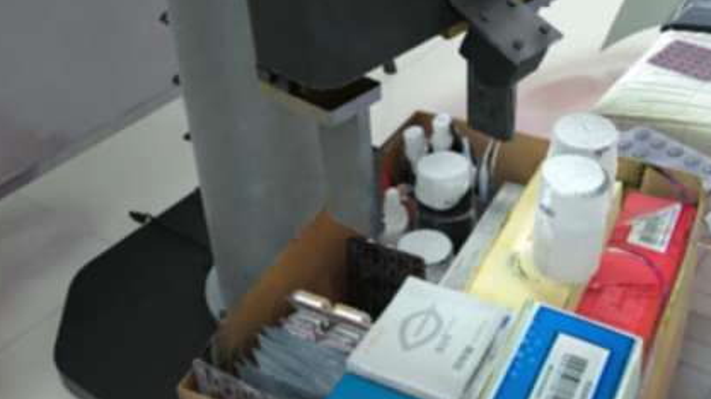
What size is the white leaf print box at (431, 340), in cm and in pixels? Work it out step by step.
Physical span: about 6.1 cm
Opposite edges: (376, 320), (484, 361)
Span in pixels = sqrt((484 - 376)^2 + (361 - 320)^2) = 116 px
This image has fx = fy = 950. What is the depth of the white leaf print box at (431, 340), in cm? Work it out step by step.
Depth = focal length * physical span / span in pixels = 950 * 6.1 / 116 = 50.0 cm
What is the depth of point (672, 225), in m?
0.562
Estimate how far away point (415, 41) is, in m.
0.336
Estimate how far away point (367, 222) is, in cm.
36.5
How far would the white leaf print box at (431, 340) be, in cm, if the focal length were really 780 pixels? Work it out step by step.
Depth = focal length * physical span / span in pixels = 780 * 6.1 / 116 = 41.0 cm
